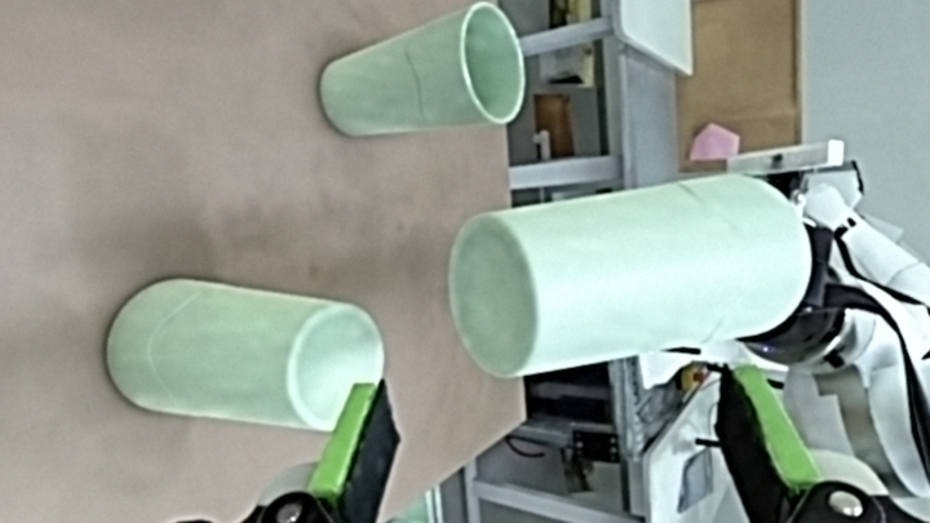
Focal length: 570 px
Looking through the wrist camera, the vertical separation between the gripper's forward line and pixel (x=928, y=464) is 18 cm down.
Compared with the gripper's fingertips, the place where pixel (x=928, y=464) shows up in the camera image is lower.
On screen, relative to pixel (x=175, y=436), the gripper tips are higher.
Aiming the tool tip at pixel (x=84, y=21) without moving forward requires 28 cm left and 8 cm up.
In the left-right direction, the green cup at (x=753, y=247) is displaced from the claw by 10 cm right.
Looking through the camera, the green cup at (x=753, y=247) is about 26 cm away.
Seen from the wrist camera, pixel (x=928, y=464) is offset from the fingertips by 26 cm right.
